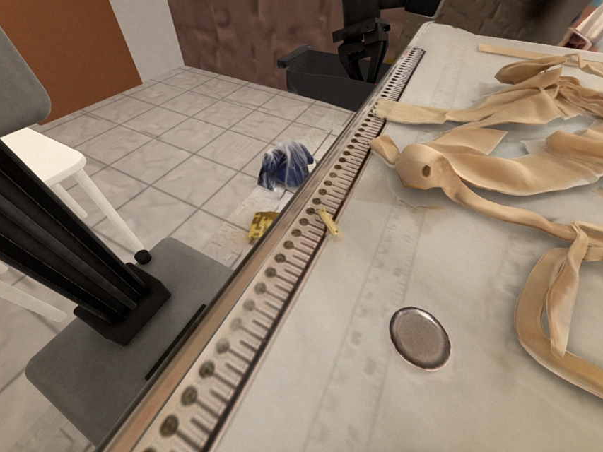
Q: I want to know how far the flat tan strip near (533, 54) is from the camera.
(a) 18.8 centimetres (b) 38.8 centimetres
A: (b)
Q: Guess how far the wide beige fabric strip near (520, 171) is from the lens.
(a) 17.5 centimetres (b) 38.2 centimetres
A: (a)
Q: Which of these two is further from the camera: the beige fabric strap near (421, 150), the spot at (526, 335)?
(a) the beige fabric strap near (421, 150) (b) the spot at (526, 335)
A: (a)
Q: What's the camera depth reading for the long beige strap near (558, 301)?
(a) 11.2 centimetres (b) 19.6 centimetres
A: (a)
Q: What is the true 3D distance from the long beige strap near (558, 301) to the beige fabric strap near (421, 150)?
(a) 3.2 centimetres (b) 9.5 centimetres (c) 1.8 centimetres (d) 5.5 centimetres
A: (b)
